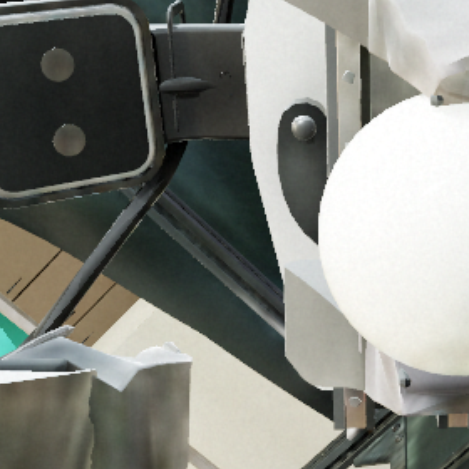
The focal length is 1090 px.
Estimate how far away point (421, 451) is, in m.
0.784
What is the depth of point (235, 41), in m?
0.265
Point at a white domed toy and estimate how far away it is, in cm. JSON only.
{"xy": [407, 230], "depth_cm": 13.3}
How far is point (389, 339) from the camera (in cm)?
14.2
